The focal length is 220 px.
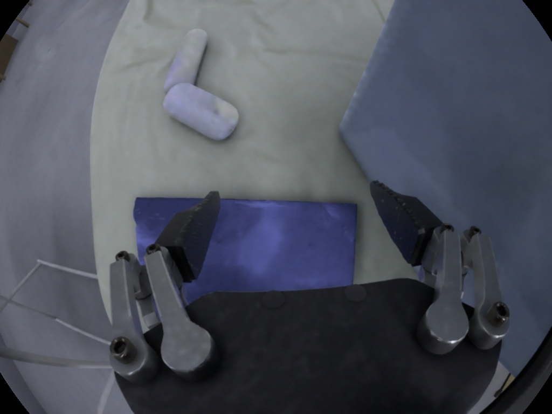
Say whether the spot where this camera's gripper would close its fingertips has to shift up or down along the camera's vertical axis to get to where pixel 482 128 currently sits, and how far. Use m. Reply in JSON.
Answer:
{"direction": "up", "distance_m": 0.021}

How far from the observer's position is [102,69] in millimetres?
259

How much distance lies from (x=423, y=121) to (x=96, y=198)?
402 millimetres

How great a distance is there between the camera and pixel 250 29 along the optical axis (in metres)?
0.251

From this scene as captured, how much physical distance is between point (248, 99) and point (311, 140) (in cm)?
9.6

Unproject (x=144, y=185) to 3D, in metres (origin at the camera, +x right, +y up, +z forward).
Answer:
(-0.178, 0.029, 0.264)

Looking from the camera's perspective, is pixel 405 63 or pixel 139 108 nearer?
pixel 405 63

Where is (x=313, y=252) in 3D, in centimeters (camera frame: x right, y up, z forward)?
(4.1, -5.0, 24.0)

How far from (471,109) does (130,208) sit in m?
0.357

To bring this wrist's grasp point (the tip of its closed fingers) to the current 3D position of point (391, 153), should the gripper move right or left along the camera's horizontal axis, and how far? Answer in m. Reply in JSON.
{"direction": "right", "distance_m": 0.083}

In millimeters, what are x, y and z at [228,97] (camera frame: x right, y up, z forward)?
(-61, 141, 257)

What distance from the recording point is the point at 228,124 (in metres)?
0.229

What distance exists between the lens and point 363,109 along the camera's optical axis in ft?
0.523

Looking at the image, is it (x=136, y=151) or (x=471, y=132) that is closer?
(x=471, y=132)

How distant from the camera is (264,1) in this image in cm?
24.7

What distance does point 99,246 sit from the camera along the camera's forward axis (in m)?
0.271

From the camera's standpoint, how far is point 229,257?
235 mm

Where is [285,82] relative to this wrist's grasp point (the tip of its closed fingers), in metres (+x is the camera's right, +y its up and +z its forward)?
(0.001, 0.148, 0.116)

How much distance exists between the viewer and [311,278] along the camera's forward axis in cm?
23.8

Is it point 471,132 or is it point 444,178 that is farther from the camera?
point 444,178

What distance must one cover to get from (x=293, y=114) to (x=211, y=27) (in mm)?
202

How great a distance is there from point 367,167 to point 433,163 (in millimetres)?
123

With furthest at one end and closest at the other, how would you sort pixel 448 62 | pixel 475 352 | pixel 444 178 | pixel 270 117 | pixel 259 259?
1. pixel 270 117
2. pixel 259 259
3. pixel 444 178
4. pixel 448 62
5. pixel 475 352

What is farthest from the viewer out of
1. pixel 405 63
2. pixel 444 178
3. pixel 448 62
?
pixel 444 178

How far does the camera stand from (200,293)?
9.35 inches

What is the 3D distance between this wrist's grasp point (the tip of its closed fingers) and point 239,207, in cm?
11.4

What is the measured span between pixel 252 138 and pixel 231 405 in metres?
0.260
